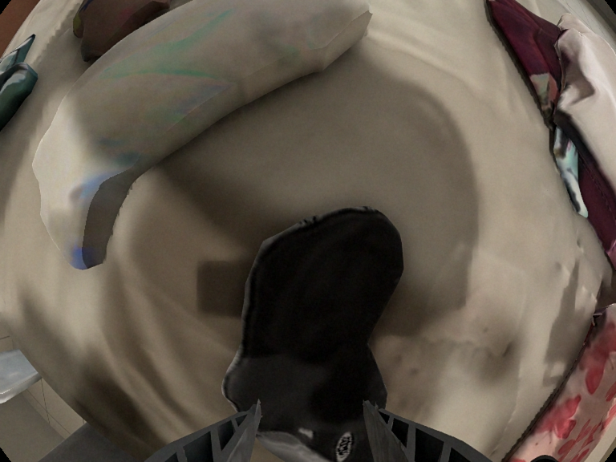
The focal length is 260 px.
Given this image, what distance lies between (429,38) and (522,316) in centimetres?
21.3

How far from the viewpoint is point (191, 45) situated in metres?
0.08

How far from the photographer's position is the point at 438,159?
137mm

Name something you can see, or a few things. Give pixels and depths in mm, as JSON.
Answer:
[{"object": "white rolled garment", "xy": [179, 74], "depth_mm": 87}]

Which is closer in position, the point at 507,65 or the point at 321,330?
the point at 321,330

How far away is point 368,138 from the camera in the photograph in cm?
13.7

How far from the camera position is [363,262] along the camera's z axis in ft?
0.40

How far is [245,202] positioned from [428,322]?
0.412ft

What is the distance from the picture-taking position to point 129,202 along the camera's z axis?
136 mm

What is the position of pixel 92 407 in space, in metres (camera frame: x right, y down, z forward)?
(-0.188, 0.153, 0.132)

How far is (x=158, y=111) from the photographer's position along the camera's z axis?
0.306 ft

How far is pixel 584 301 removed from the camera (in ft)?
0.44

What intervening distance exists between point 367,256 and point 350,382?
7.1 centimetres

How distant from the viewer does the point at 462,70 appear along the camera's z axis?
0.456ft

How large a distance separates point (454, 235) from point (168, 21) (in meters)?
0.19

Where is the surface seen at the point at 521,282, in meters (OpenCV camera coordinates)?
(0.148, 0.036, 0.134)
